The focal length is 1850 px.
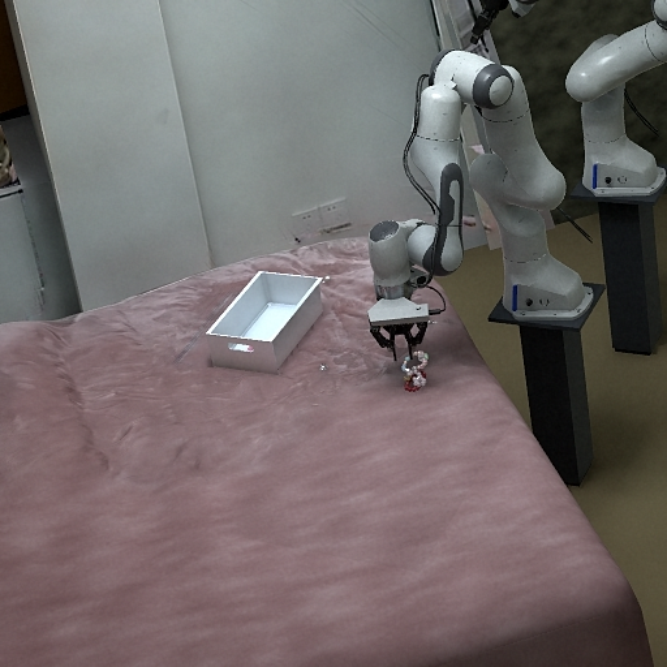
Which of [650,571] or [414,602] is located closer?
[414,602]

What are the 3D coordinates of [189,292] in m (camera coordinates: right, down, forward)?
(-0.378, -0.108, 4.861)

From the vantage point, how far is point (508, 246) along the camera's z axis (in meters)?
4.46

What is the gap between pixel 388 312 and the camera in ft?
13.87

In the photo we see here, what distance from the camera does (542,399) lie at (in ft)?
15.32

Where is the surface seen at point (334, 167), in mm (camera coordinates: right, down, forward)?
(2, -504, 5617)

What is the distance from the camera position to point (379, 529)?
3.91 metres

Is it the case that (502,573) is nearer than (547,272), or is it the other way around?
(502,573)

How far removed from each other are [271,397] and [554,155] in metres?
1.77

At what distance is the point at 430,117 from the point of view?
13.535 feet

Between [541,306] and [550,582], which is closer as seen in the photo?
[550,582]

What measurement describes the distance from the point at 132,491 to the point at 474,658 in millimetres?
948

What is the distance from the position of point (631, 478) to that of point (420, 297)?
73.3 cm

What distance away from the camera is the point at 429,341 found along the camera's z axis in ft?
14.71

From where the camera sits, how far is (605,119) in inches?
191.57

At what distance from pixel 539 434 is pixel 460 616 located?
1.17 m

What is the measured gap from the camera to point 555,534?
12.484 feet
